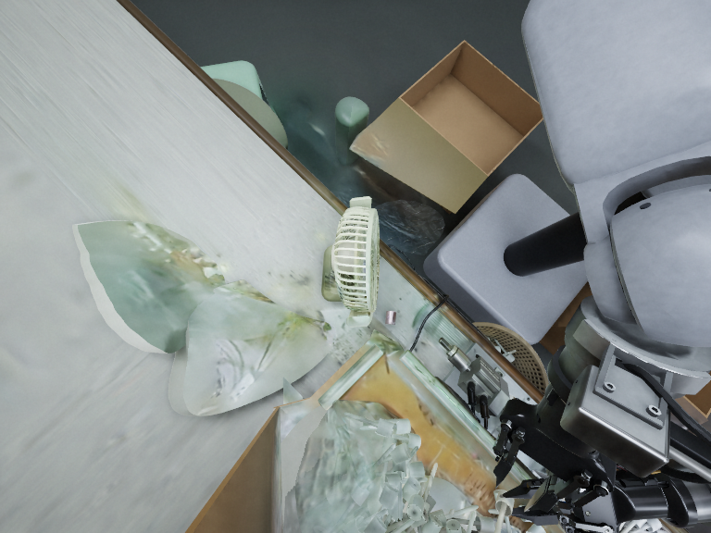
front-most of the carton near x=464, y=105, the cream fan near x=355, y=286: cream fan
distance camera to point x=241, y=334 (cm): 57
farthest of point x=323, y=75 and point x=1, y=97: point x=323, y=75
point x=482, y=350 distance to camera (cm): 60
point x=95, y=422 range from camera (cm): 54
